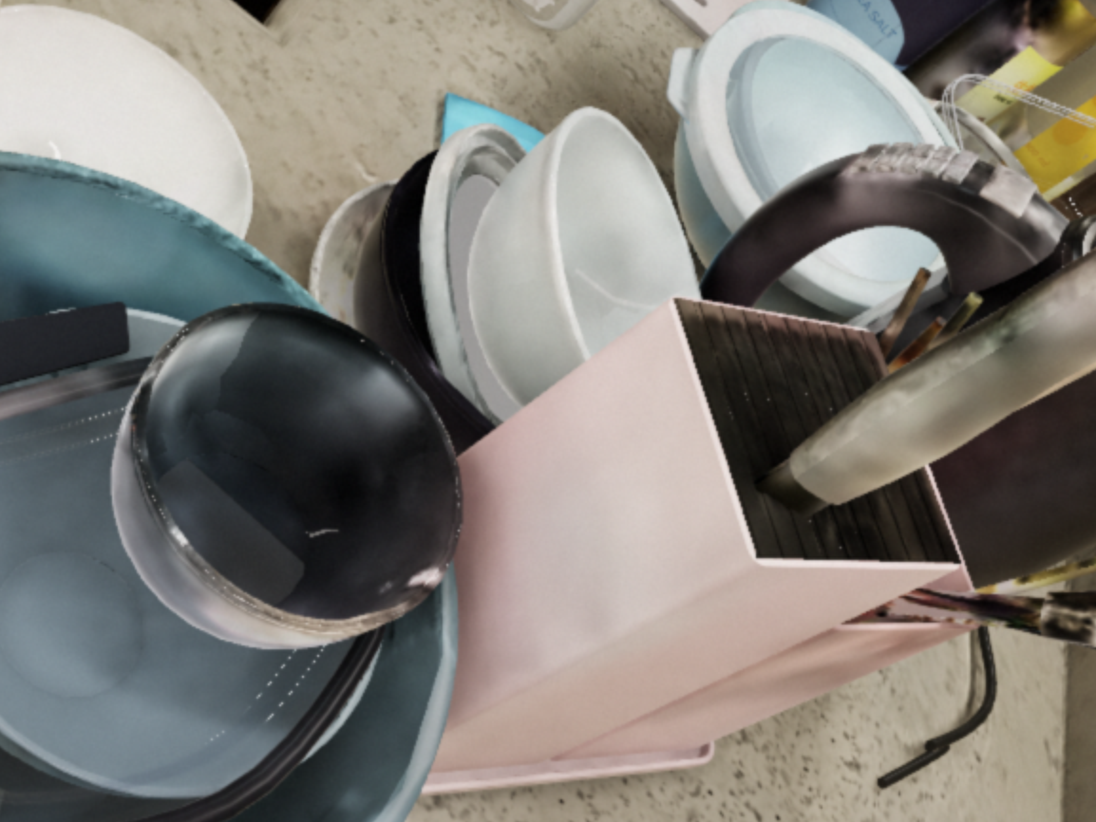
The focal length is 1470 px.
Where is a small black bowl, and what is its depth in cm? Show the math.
Position in the image: (384, 538)
Opposite edges: (112, 475), (461, 475)
Span in the image = 461 - 112 = 349 px
True span ~ 11.1 cm
Depth = focal length * true span / span in the image = 1470 * 11.1 / 349 = 46.8 cm
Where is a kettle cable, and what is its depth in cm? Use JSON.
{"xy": [937, 745], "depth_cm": 77.9}
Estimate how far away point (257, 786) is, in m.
0.439
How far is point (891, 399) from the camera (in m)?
0.381
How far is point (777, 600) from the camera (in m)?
0.452
